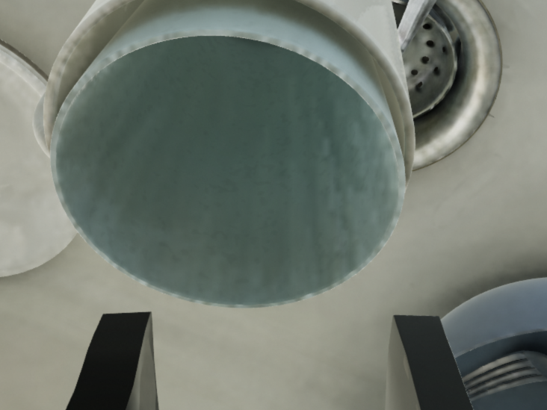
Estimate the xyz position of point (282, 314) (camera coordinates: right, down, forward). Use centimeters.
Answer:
(0.5, 6.1, 43.3)

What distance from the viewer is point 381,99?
0.183 metres

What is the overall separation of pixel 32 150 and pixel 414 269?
203 millimetres

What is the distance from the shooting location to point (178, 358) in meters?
0.431

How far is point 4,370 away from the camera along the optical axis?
0.386 m

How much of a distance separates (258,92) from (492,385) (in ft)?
0.801

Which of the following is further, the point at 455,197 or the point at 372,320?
the point at 372,320

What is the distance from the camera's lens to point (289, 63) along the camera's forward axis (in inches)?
11.57

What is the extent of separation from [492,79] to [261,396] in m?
0.214

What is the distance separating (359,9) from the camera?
0.187 m

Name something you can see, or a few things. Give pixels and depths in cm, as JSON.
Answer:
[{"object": "fork", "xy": [545, 367], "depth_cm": 41.3}, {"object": "blue-green cup", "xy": [276, 120], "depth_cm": 27.4}]

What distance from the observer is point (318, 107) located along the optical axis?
267 millimetres

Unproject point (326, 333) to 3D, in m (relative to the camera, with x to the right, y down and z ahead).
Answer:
(0.030, 0.072, 0.438)

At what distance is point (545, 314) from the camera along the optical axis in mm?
338

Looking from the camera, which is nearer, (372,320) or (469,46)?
(469,46)

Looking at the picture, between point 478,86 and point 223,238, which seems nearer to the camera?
point 223,238

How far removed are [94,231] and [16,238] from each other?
195mm

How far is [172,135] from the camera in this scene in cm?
25.5
